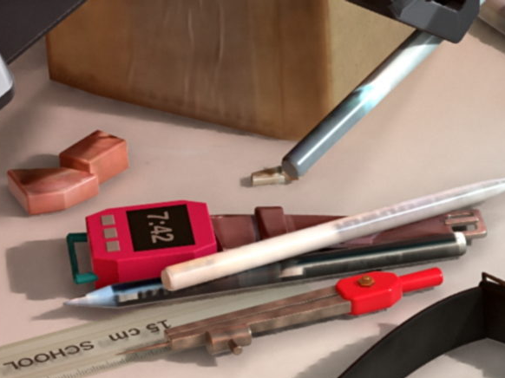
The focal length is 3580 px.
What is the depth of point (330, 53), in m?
1.278
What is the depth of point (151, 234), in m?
1.214
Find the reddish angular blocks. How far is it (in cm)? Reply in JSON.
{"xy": [101, 154], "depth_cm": 127.3}
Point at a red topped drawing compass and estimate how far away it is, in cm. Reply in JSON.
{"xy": [216, 337], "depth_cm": 116.9}
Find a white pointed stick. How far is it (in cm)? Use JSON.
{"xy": [349, 230], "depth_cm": 121.5}
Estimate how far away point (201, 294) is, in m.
1.204
